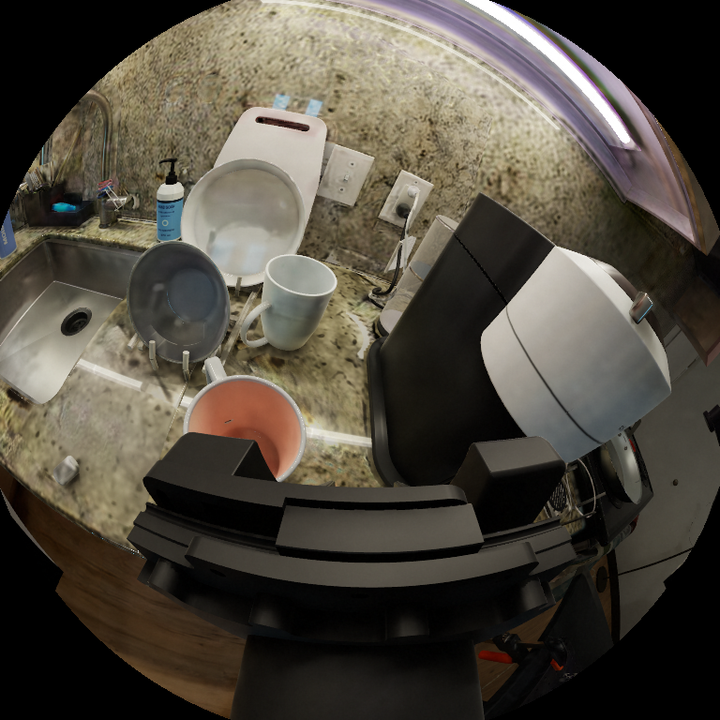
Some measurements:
| max dimension of the white mug at x=286, y=303 | 13 cm |
| nearer the camera, the white mug at x=286, y=303 or the blue soap bottle | the white mug |
| Euclidean the dish at x=189, y=290–the blue soap bottle at x=170, y=203 | 29 cm |
